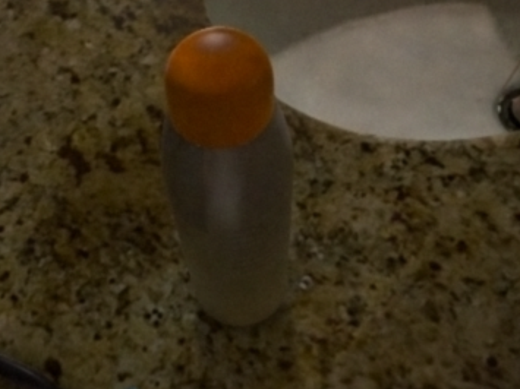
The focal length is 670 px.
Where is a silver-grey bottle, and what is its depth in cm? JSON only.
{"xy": [224, 198], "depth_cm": 24.0}
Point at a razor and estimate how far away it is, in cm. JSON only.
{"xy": [27, 382], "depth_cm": 35.4}
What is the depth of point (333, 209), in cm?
39.8
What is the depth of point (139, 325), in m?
0.38
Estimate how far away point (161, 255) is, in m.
0.40
